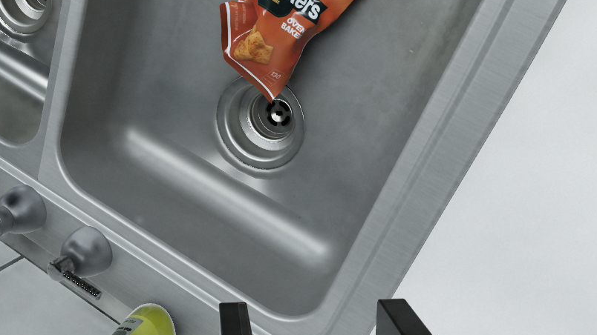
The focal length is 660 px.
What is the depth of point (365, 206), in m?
0.72
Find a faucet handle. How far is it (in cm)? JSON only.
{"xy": [67, 265], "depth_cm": 72.5}
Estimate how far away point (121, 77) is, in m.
0.79
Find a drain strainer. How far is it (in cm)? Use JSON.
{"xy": [281, 117], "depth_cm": 81.1}
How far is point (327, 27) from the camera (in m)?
0.69
